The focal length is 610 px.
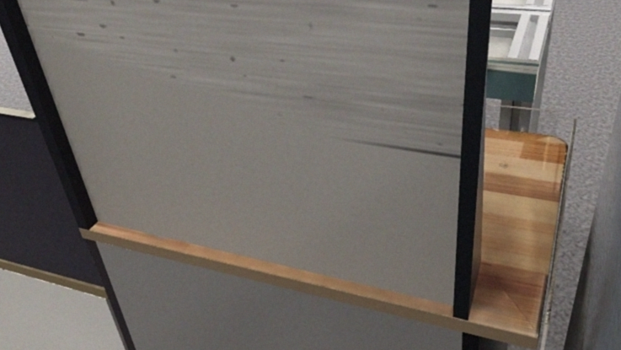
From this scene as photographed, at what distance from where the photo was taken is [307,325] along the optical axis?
19.14 inches

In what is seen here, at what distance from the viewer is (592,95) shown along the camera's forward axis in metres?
1.668

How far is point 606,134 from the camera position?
1.504 m

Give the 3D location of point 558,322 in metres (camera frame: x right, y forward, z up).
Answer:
(0.424, 1.041, -0.253)

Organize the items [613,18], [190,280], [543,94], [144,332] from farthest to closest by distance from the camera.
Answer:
1. [613,18]
2. [543,94]
3. [144,332]
4. [190,280]

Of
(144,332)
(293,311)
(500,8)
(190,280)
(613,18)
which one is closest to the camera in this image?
(293,311)

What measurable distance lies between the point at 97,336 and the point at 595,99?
4.818 feet

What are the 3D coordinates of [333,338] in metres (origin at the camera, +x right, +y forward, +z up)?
(0.018, 0.482, -0.129)

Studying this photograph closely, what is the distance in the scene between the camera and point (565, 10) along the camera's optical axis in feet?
7.187

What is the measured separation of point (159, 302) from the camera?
553 mm

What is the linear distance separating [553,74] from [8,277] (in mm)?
1598

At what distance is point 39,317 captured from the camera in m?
0.663

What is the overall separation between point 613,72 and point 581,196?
64.1 cm

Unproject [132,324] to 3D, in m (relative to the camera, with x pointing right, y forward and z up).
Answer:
(-0.172, 0.594, -0.145)

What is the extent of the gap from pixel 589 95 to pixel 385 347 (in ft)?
4.738

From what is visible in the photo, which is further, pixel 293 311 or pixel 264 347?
pixel 264 347

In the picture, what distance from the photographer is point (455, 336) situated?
0.427 m

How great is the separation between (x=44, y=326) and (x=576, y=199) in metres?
1.080

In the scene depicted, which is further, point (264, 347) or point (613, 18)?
point (613, 18)

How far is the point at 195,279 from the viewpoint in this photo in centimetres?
51.1

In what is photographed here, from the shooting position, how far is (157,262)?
519 millimetres

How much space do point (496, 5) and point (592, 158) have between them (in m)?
0.692
